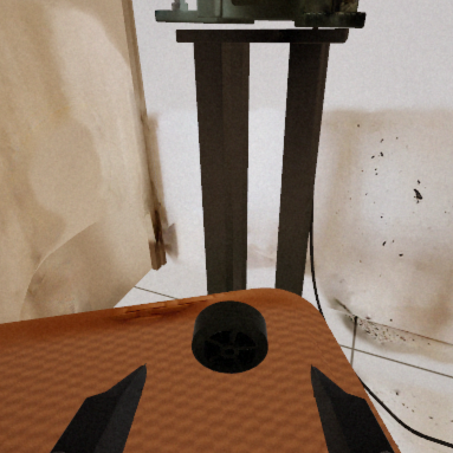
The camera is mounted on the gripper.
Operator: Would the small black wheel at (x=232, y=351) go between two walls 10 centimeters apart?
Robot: yes
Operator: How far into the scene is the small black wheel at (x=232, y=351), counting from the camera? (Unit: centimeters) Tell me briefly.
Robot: In this image, the depth of the small black wheel at (x=232, y=351) is roughly 18.3 centimeters.
